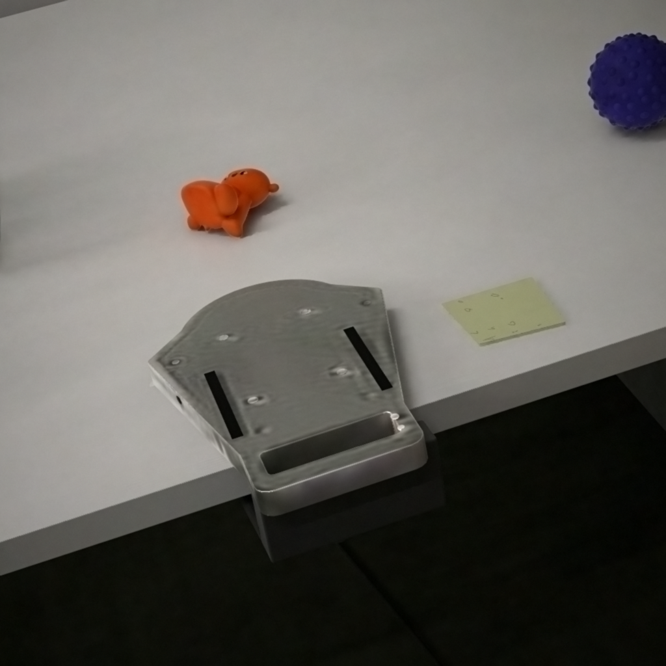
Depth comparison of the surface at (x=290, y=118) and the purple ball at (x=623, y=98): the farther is the surface at (x=290, y=118).
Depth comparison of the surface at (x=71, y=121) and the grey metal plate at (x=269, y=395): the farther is the surface at (x=71, y=121).
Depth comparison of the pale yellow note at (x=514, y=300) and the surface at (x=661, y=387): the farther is the surface at (x=661, y=387).
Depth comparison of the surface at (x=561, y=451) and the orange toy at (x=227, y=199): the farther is the surface at (x=561, y=451).
